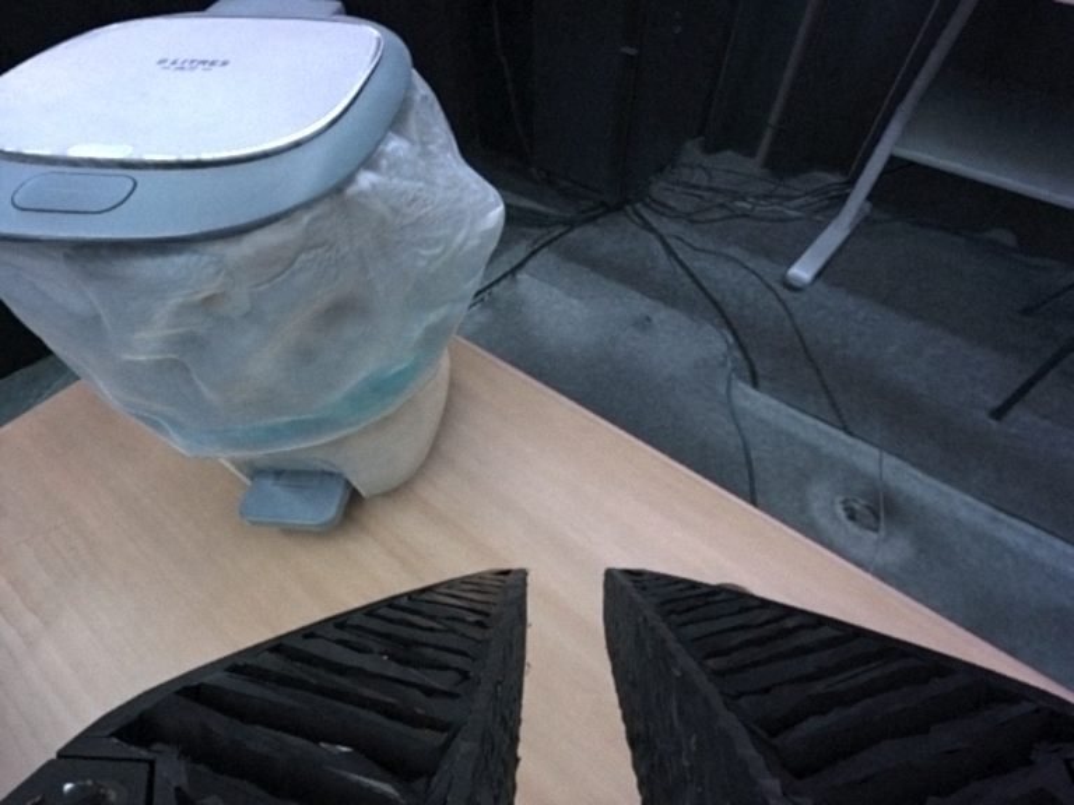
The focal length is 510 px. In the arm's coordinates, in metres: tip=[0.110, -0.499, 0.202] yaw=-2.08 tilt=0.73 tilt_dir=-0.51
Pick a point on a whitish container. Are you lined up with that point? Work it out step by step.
Whitish container: at (369, 259)
Spot straight below the gripper: (546, 730)
Error right in the picture ≈ -0.081 m
Error up in the picture ≈ 0.169 m
Picture right, in the arm's axes = (cos(yaw), sin(yaw)) = (cos(-2.08), sin(-2.08)) = (-0.487, -0.873)
Picture up, in the arm's axes = (-sin(yaw), cos(yaw)) = (0.873, -0.487)
Move = error right × picture right + error up × picture up = -0.081 × (-0.487, -0.873) + 0.169 × (0.873, -0.487) = (0.187, -0.012) m
Target = tip + move = (0.110, -0.499) + (0.187, -0.012) = (0.297, -0.511) m
Length of the move = √(0.187² + (-0.012)²) = 0.187 m
Lined up (within 0.02 m)? 0.187 ≥ 0.02, so no
